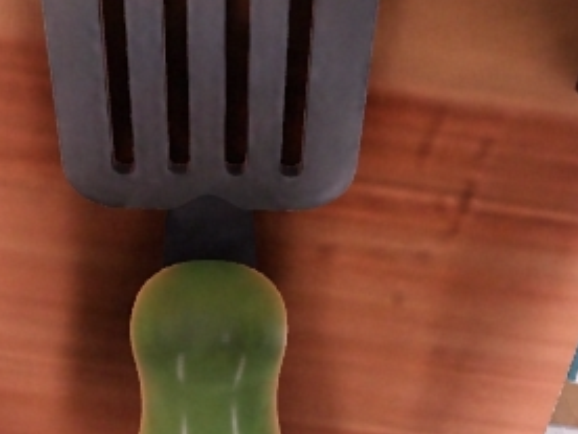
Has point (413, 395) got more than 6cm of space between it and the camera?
Yes.

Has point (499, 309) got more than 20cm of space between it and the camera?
No.

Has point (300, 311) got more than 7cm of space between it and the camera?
Yes.

